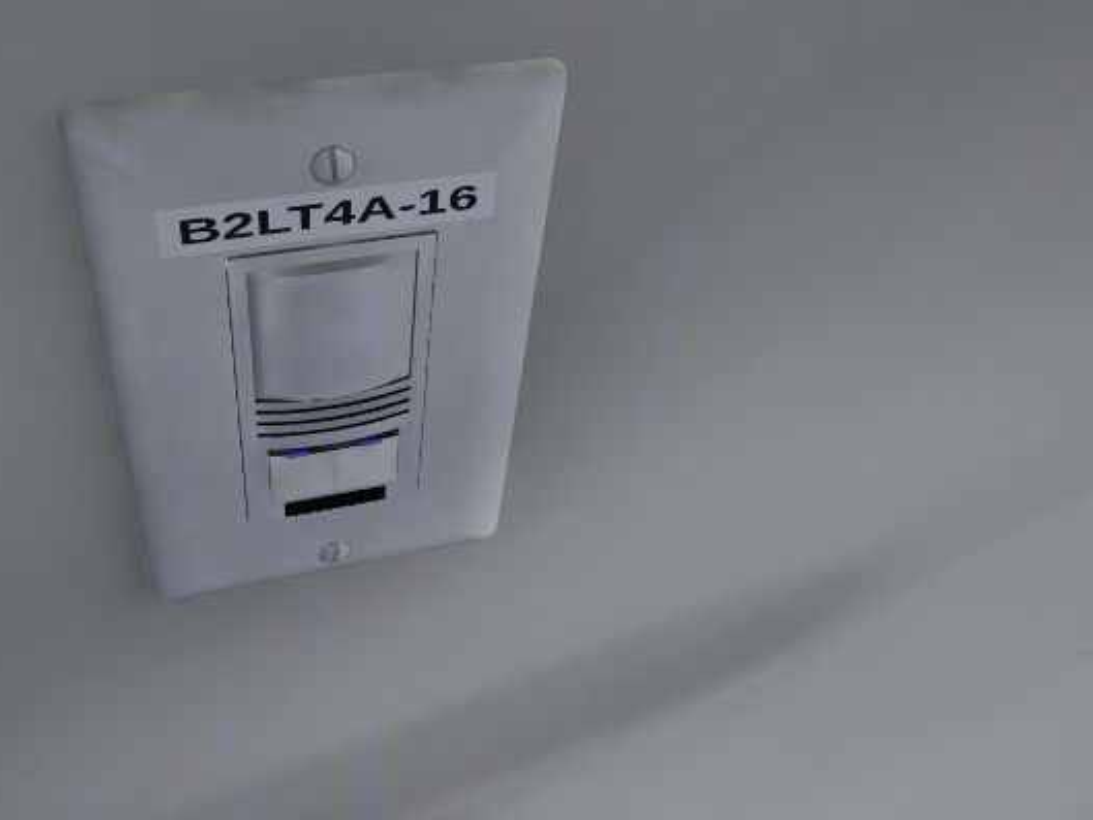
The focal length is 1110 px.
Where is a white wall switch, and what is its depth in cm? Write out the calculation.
Location: (381, 219)
Endpoints: (101, 353), (530, 312)
Size in pixels = √((530 - 101)² + (353 - 312)²) = 431 px
Physical size ≈ 7.4 cm
Distance from the camera = focal length × physical size / size in pixels = 1110 × 7.4 / 431 = 19.1 cm
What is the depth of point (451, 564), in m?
0.257
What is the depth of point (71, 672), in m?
0.244
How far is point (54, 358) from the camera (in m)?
0.182
